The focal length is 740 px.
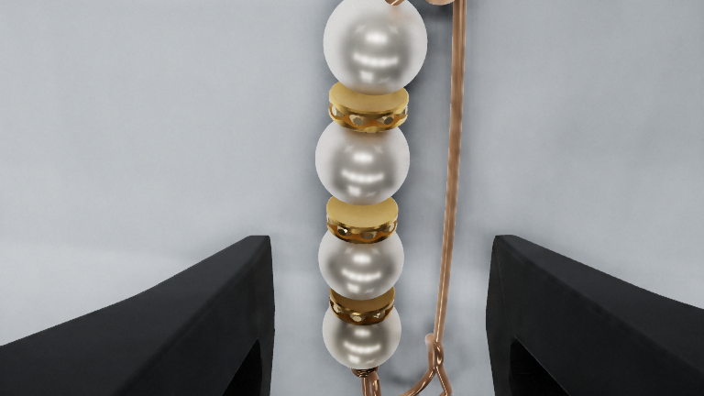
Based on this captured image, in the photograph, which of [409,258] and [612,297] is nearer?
[612,297]

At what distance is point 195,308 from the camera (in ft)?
0.190

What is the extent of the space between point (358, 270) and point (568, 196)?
0.100 ft

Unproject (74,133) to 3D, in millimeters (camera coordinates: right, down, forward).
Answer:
(-35, -8, 93)

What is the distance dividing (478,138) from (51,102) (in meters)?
0.053

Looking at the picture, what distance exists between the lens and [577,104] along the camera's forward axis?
0.298 ft

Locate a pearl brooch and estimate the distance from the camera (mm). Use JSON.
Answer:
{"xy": [374, 159], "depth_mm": 83}

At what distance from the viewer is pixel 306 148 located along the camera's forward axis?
0.310 feet

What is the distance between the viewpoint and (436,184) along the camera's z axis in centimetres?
9.8

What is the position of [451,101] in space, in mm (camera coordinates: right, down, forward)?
(12, -11, 87)

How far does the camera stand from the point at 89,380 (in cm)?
4.2

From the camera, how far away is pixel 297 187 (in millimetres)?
98

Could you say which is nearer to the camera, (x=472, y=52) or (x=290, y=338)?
(x=472, y=52)

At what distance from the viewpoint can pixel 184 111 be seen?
9.1 centimetres

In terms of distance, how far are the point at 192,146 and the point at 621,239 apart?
6.0cm

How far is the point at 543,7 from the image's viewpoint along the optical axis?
0.084 meters

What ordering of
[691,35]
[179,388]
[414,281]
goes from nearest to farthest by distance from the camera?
[179,388] < [691,35] < [414,281]
